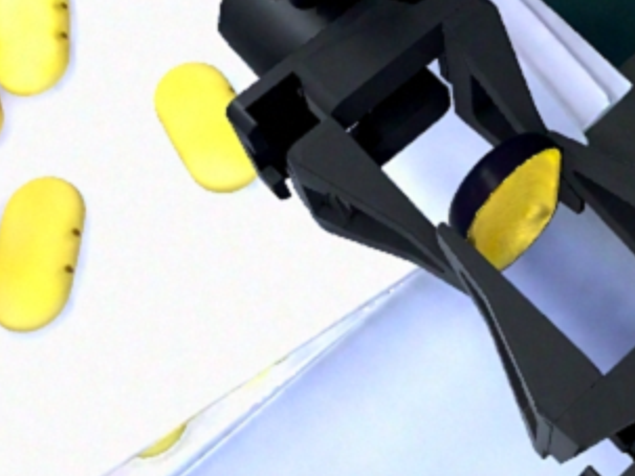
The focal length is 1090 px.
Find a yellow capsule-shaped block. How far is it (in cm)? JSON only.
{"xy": [40, 294], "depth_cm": 53.5}
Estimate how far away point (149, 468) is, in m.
0.520
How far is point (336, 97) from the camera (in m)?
0.371
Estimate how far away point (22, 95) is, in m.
0.595
